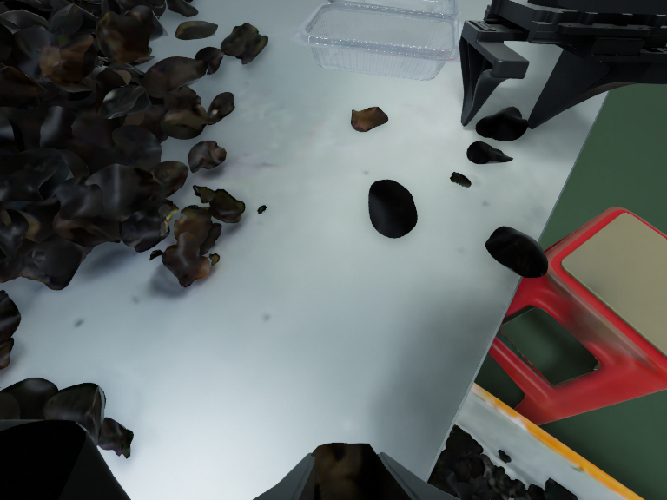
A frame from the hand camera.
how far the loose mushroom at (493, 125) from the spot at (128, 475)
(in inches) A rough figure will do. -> 16 inches
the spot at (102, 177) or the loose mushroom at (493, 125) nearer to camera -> the spot at (102, 177)
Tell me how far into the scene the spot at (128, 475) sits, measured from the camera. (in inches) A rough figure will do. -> 7 inches
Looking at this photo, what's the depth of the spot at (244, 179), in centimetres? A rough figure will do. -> 29 centimetres
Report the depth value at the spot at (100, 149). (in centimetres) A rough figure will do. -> 28 centimetres
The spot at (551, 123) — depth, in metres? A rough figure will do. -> 0.32 metres
